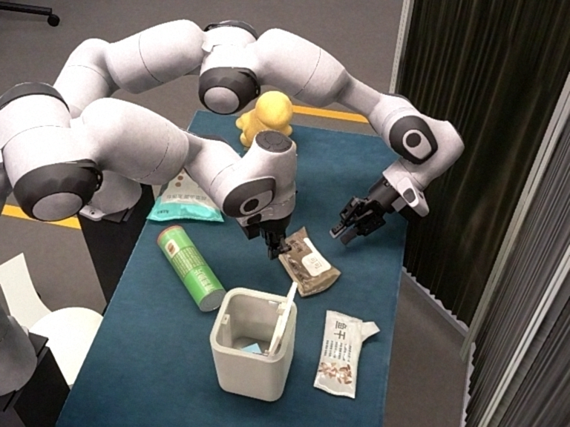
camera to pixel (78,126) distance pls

It's about 101 cm away.

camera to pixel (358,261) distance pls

It's about 160 cm away.

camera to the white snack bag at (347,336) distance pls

It's about 145 cm away.

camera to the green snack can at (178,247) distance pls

It's about 155 cm away.

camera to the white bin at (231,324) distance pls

It's about 142 cm away.

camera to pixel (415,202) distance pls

It's about 147 cm away.

